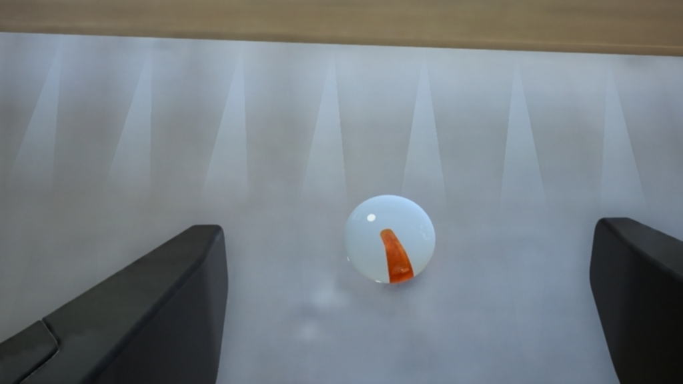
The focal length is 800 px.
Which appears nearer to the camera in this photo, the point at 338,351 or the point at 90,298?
the point at 90,298

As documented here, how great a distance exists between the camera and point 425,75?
0.576 feet

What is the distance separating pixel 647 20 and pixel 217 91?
93mm

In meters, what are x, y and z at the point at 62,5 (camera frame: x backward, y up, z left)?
(-0.174, 0.040, 0.060)

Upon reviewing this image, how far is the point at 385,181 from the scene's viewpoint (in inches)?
6.51

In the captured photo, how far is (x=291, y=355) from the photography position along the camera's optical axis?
0.495 feet

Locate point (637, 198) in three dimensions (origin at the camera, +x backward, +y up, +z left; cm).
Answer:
(-16.3, -0.1, -6.0)

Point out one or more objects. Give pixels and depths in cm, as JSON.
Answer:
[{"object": "glass bead", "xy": [399, 237], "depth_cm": 15.1}]

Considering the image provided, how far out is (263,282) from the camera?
0.514ft

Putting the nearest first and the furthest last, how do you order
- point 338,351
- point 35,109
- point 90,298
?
1. point 90,298
2. point 338,351
3. point 35,109

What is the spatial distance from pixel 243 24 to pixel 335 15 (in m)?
0.021

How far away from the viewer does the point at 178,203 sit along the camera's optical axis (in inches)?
6.44

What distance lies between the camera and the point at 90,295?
0.277 ft

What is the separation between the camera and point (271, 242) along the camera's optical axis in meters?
0.160

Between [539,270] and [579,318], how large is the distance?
0.038 ft

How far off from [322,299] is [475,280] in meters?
0.030

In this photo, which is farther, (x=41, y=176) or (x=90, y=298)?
(x=41, y=176)

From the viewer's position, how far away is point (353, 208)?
0.163 meters
